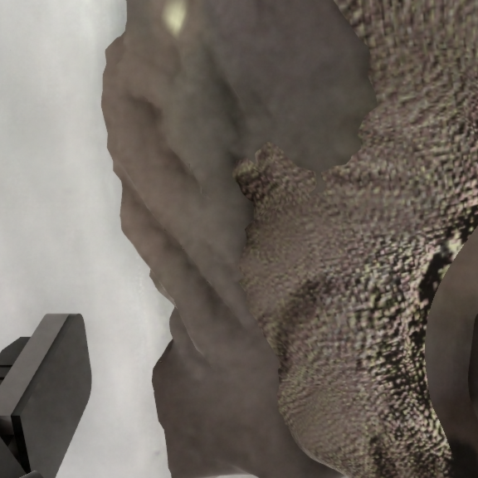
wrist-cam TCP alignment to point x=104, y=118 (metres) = left 0.038, up 0.048
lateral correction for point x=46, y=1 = left
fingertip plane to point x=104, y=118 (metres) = 0.011
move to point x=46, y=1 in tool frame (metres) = left 0.058, up 0.069, forward 0.045
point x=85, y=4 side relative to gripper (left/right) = left
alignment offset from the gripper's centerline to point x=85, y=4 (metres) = left 0.049, up 0.067
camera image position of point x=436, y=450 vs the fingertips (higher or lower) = lower
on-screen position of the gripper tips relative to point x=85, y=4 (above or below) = below
